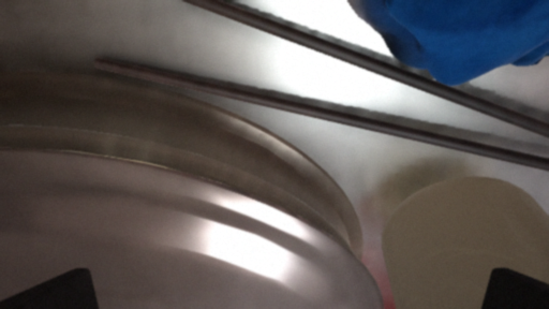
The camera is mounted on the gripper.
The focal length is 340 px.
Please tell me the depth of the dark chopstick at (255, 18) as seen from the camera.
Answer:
155 mm
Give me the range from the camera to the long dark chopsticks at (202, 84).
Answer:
178 mm
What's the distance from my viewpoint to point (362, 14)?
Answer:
139 mm
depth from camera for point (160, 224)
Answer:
168 mm
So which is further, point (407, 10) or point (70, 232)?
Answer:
point (70, 232)
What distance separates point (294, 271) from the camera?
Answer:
201 mm
